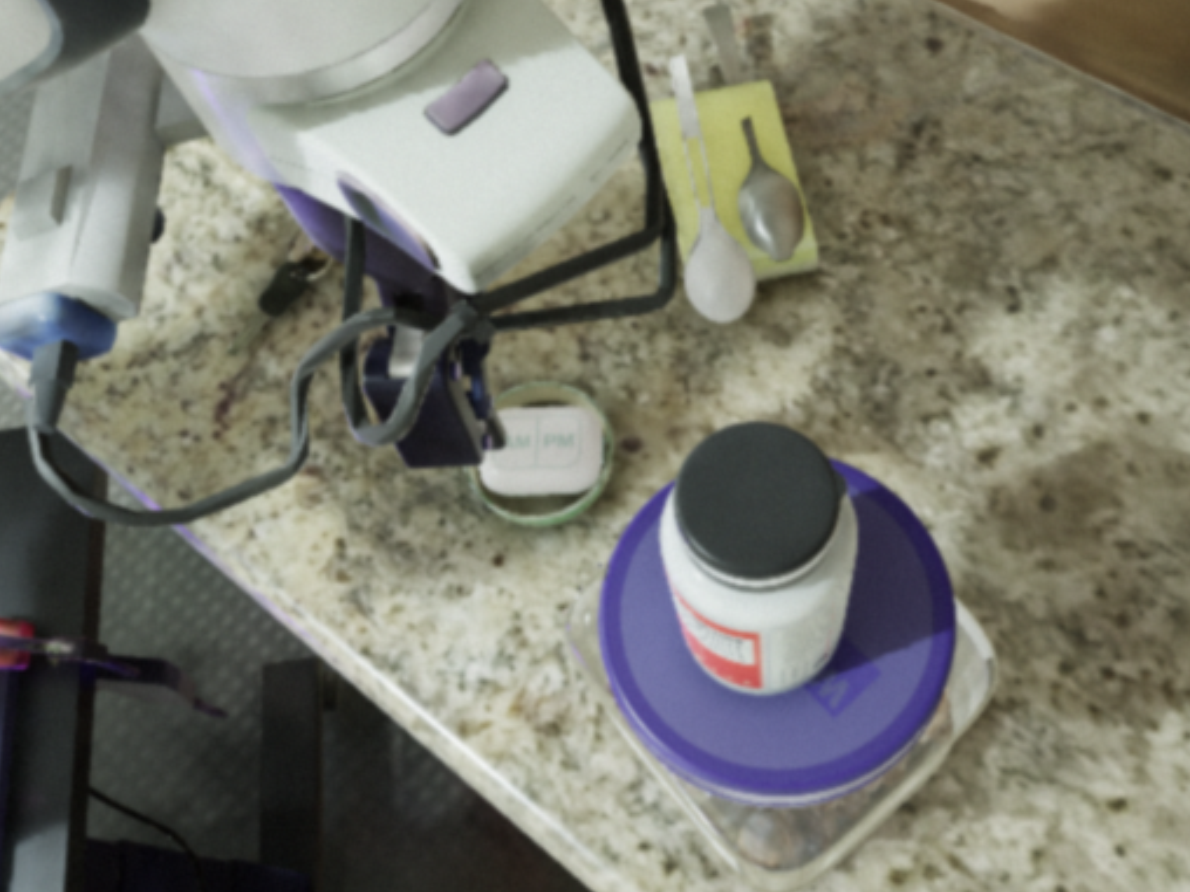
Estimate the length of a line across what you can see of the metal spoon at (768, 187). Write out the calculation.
Actual span ≈ 2.9 cm
Edge pixels: (738, 196), (792, 182)
Span in pixels = √((792 - 738)² + (196 - 182)²) = 56 px
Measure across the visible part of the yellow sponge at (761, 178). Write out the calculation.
Actual span ≈ 4.7 cm
Edge pixels: (712, 193), (796, 169)
Span in pixels = √((796 - 712)² + (193 - 169)²) = 87 px
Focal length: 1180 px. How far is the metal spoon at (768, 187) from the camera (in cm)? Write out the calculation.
Distance from the camera = focal length × actual span / span in pixels = 1180 × 2.9 / 56 = 61.1 cm
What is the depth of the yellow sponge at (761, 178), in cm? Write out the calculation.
Distance from the camera = focal length × actual span / span in pixels = 1180 × 4.7 / 87 = 63.7 cm
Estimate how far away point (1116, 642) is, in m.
0.531
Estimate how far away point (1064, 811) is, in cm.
50.4
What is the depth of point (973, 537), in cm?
55.7
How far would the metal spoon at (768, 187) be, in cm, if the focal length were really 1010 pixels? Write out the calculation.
Distance from the camera = focal length × actual span / span in pixels = 1010 × 2.9 / 56 = 52.3 cm
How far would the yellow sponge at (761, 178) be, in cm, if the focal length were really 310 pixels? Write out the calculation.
Distance from the camera = focal length × actual span / span in pixels = 310 × 4.7 / 87 = 16.7 cm
